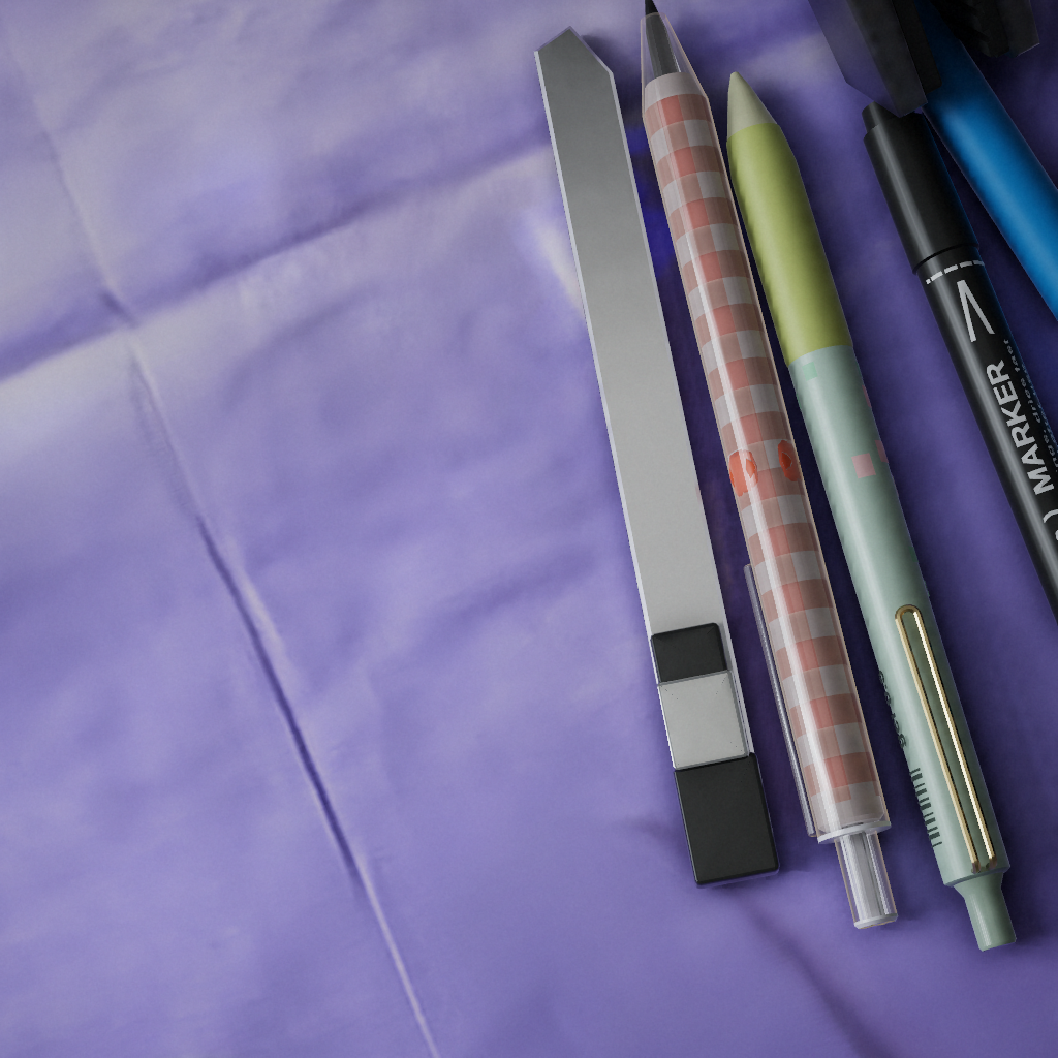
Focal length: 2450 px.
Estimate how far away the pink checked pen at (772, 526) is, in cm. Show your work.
Real span ≈ 13.8 cm
Opposite edges: (644, 15), (873, 926)
Span in the image = √((873 - 644)² + (926 - 15)²) = 939 px
Distance from the camera = focal length × real span / span in the image = 2450 × 13.8 / 939 = 36.0 cm
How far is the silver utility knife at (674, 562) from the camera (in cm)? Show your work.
Real span ≈ 13.0 cm
Opposite edges: (567, 27), (738, 882)
Span in the image = √((738 - 567)² + (882 - 27)²) = 872 px
Distance from the camera = focal length × real span / span in the image = 2450 × 13.0 / 872 = 36.5 cm
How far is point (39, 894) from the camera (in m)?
0.349
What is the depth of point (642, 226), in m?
0.363
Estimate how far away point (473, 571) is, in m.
0.356
